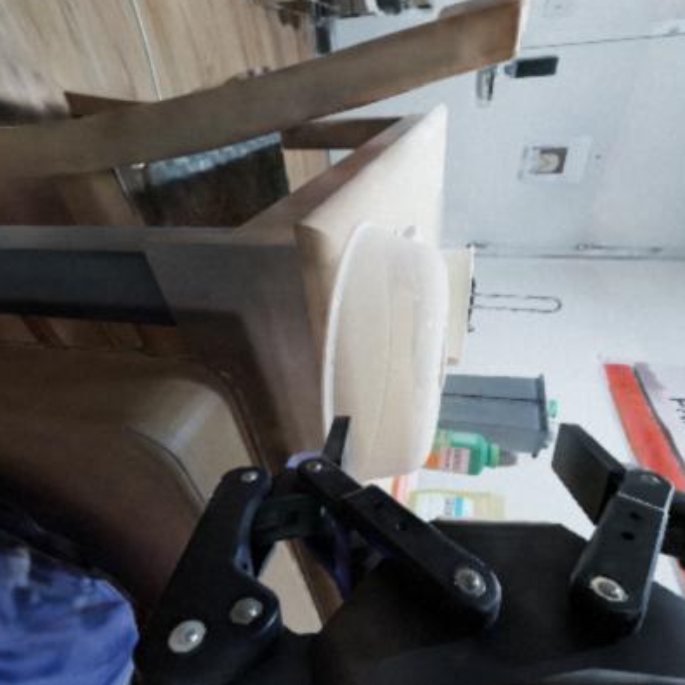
[INFO] TCP to the plastic dome lid located at (x=408, y=368) along tool axis (inches): 1.9
[INFO] the plastic dome lid located at (x=408, y=368) height off gripper centerline, wrist view (inches; count down as positive): -0.5
[INFO] forward reach from the gripper tips to point (x=293, y=96) (inches): 9.8
